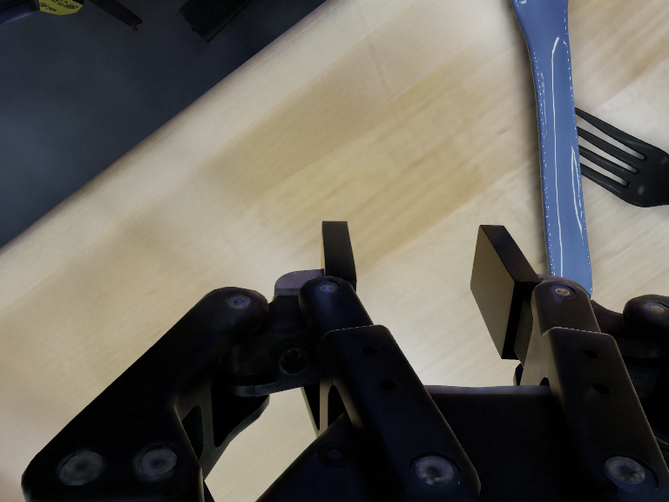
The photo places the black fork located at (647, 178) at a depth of 255 mm.
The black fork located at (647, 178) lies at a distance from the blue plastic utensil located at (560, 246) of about 46 mm.
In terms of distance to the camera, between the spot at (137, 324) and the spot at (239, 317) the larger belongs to the spot at (137, 324).
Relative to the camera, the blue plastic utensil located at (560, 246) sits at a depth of 258 mm.
